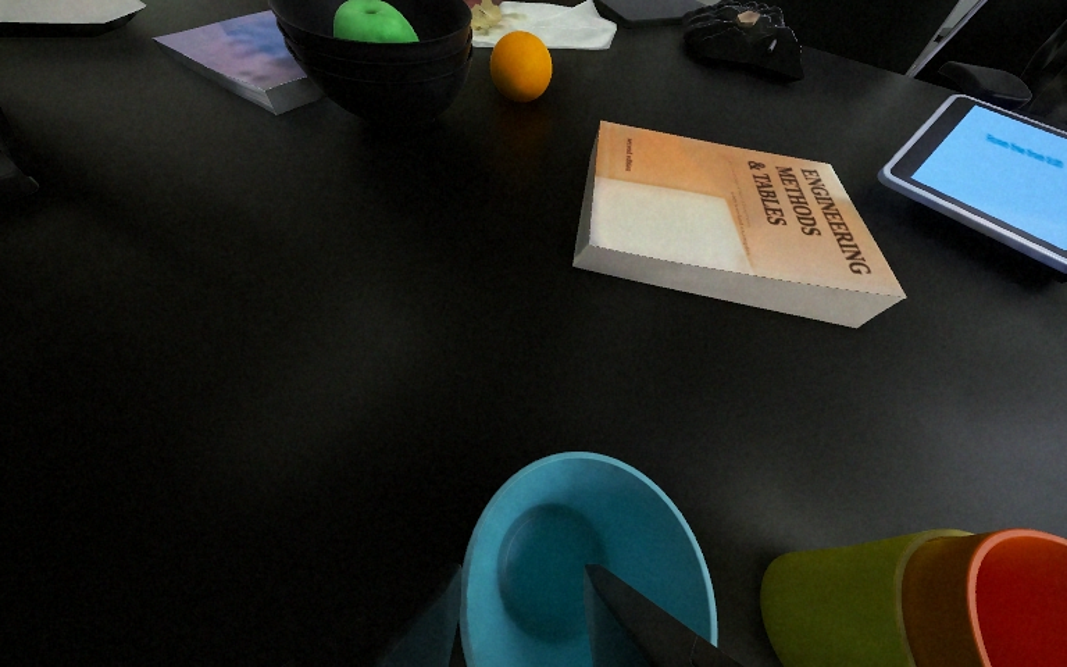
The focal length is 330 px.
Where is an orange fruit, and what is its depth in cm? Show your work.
Pixel: (513, 61)
Endpoints: (490, 66), (551, 66)
Span in the image = 551 − 490 = 61 px
Real span ≈ 7.2 cm
Depth = focal length × real span / span in the image = 330 × 7.2 / 61 = 39.0 cm
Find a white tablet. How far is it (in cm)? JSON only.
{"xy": [964, 181], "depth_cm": 34.8}
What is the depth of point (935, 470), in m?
0.217
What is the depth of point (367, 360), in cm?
21.6
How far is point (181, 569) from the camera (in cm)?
15.2
